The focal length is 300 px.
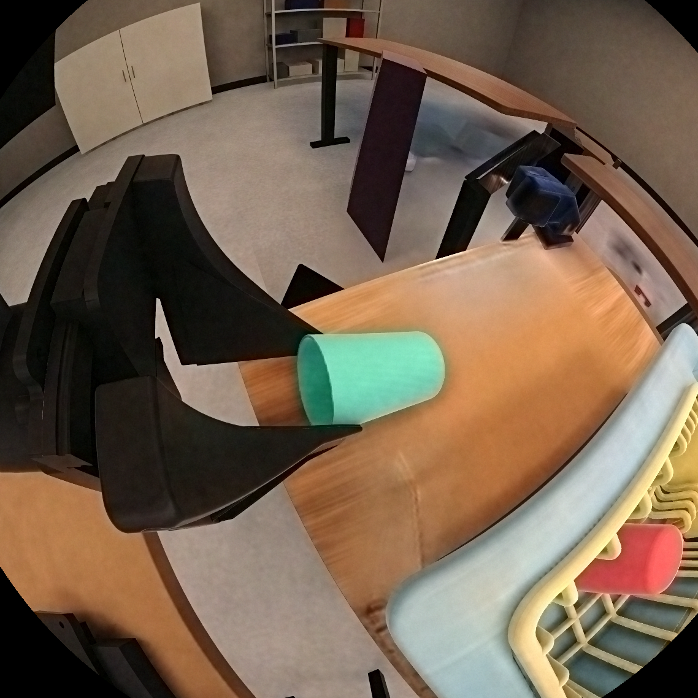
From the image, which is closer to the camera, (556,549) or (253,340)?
(556,549)

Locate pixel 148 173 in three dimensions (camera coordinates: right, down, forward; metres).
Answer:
(-0.056, -0.046, 0.059)

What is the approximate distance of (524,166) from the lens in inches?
7.99

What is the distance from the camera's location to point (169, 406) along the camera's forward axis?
0.040 m

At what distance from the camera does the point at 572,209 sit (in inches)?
7.88

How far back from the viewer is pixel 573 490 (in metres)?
0.078

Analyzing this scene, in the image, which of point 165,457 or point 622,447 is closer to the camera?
point 165,457

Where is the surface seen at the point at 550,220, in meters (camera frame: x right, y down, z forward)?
(0.186, -0.117, 0.214)

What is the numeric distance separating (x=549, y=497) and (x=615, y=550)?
0.125 feet

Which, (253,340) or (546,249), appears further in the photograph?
(546,249)

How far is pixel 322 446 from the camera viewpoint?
0.124 metres

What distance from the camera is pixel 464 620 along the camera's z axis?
0.060m

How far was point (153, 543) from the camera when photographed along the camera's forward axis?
159 mm

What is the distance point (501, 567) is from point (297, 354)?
0.132m

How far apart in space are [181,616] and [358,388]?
0.708 feet

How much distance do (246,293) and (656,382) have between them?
0.205 meters

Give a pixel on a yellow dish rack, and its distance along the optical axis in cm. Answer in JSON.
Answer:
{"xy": [680, 445], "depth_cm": 7.4}

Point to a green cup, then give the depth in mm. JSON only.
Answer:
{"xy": [402, 370], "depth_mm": 137}

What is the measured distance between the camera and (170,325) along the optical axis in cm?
10.9
